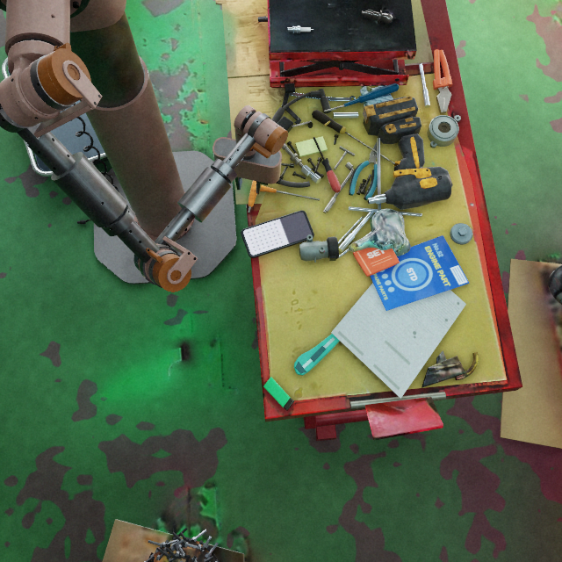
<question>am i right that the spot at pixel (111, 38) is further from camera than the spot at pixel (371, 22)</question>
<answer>No.</answer>
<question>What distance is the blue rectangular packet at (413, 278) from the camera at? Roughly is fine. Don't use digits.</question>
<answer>One hundred sixty-six centimetres.</answer>
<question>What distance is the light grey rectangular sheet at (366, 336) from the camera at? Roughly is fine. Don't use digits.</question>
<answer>One hundred sixty-one centimetres.</answer>
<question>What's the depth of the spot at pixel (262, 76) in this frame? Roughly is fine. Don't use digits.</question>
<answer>One hundred eighty-five centimetres.</answer>
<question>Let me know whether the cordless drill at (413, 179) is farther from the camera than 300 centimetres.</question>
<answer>No.</answer>
